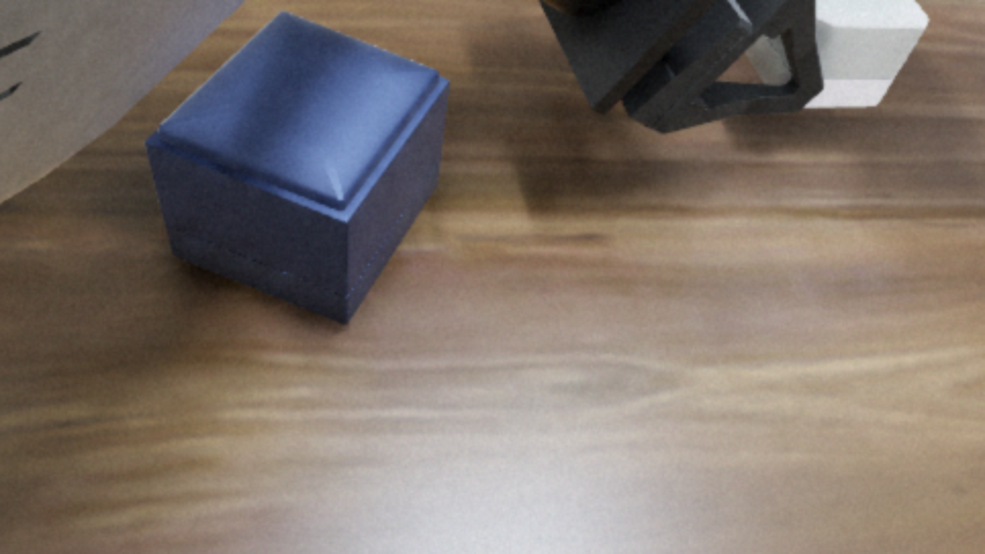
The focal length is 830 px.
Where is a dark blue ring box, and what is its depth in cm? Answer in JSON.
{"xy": [258, 174], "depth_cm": 21.3}
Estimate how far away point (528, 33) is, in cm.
35.8
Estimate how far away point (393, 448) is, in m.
0.230
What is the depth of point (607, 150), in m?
0.323
